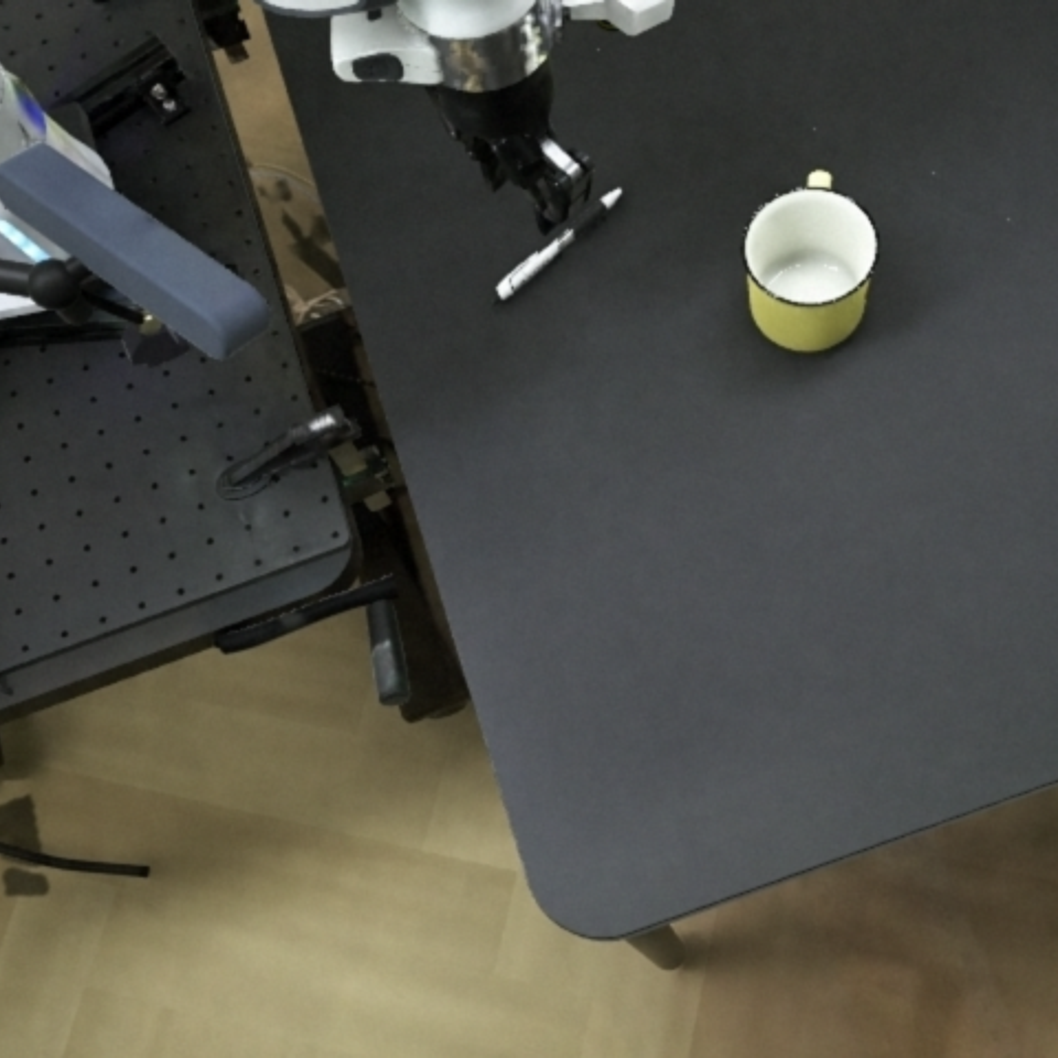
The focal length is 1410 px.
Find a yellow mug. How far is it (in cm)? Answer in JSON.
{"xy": [818, 272], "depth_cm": 107.4}
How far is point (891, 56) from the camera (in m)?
1.140
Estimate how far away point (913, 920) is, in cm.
161.6
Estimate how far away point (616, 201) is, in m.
1.120
